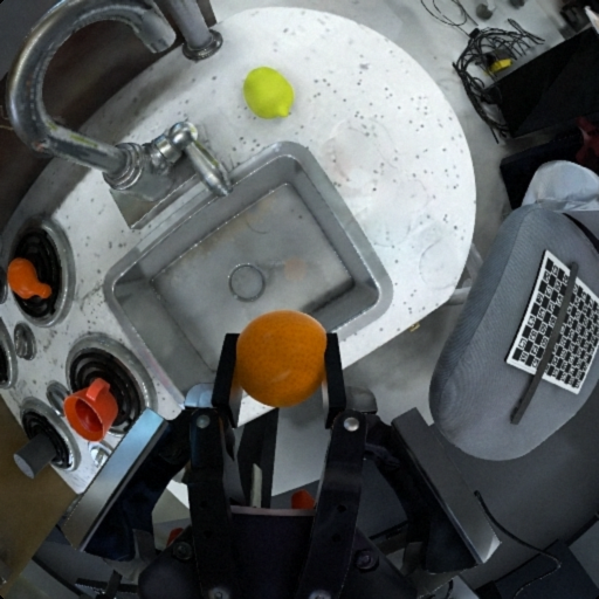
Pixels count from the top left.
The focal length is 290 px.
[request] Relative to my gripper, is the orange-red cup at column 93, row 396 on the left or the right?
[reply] left
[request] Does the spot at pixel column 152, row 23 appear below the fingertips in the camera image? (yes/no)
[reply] No.
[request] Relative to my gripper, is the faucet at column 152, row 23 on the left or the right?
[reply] left
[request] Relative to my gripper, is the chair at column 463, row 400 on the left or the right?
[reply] right
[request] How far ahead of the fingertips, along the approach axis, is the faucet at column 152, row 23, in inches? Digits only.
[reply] 3.0
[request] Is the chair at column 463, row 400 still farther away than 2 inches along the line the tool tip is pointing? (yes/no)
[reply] Yes.
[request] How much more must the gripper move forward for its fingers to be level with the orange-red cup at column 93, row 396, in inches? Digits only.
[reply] 0.7
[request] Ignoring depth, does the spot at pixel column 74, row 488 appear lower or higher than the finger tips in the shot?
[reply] Lower.
